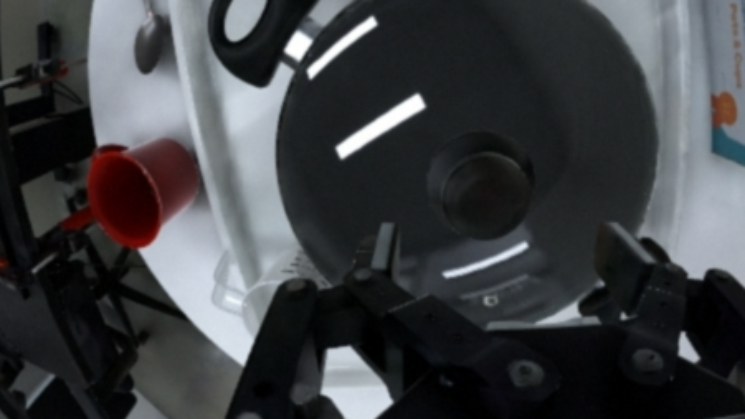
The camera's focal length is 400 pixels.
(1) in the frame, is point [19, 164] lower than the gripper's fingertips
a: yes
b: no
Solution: b
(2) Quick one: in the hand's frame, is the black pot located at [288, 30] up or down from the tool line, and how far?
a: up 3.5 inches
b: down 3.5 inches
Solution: a
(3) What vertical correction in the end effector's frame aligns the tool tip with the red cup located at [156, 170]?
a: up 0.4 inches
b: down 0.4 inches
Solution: b
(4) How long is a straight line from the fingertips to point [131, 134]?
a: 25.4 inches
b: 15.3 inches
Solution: b
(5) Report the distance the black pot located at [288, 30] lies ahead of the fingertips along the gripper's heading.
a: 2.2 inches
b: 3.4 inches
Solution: b
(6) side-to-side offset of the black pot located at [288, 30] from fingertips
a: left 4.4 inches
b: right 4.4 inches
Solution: a
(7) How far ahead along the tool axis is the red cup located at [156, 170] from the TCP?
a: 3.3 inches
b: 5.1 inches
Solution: b
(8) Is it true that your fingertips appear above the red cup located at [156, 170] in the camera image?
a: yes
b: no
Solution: b
